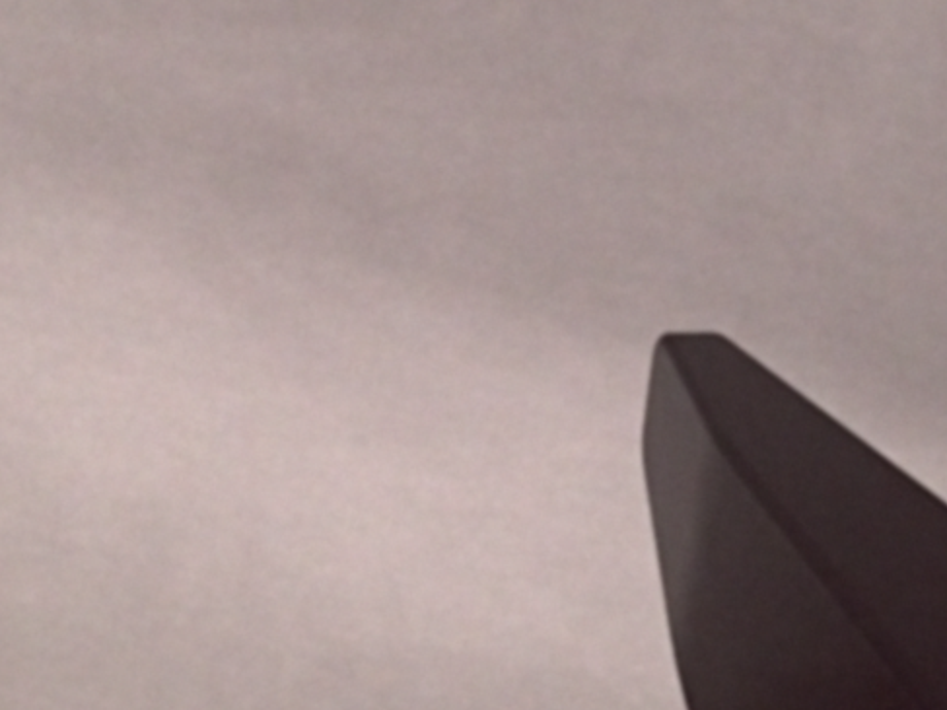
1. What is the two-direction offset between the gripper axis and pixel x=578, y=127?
Right by 1.3 inches / down by 0.8 inches
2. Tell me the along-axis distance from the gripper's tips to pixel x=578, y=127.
3.2 inches
